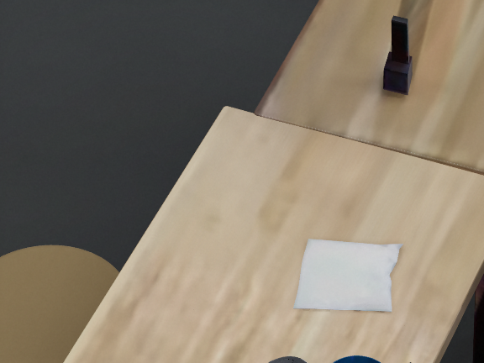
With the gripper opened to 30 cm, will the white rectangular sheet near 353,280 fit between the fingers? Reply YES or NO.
YES
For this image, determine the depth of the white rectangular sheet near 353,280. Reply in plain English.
The depth of the white rectangular sheet near 353,280 is 449 cm.
